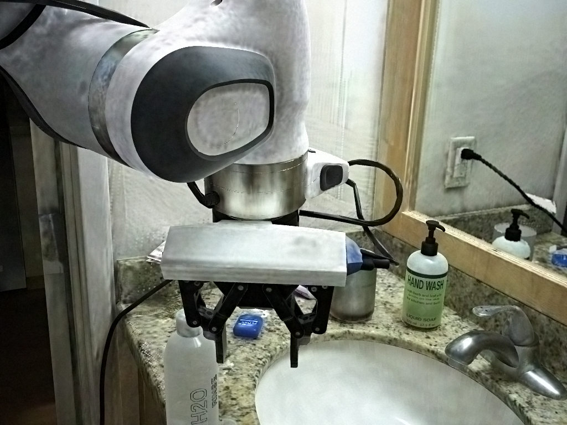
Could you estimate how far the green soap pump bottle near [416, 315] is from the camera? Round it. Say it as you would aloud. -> Ninety-five centimetres.
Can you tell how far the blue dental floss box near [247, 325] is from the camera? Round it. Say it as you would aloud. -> Ninety-two centimetres.
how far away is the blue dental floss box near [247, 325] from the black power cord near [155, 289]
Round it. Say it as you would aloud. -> Eighteen centimetres.
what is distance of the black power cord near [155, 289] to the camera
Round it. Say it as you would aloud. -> Ninety-seven centimetres.
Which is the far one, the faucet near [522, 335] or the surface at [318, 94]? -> The surface at [318, 94].
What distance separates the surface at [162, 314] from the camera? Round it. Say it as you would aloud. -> Ninety-eight centimetres.
